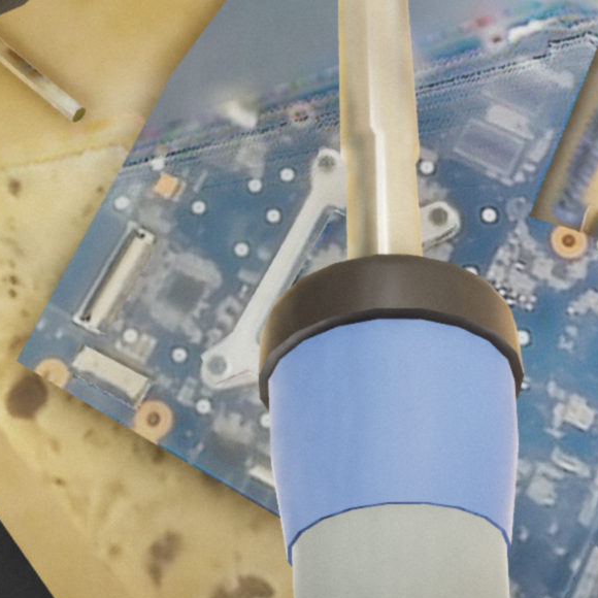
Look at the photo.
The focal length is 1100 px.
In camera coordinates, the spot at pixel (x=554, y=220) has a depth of 25 centimetres.
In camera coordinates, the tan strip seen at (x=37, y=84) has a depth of 27 centimetres.
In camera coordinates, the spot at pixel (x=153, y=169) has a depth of 25 centimetres.
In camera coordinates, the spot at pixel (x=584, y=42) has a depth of 25 centimetres.
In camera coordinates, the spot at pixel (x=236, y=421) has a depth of 24 centimetres.
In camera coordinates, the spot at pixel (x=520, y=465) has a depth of 23 centimetres.
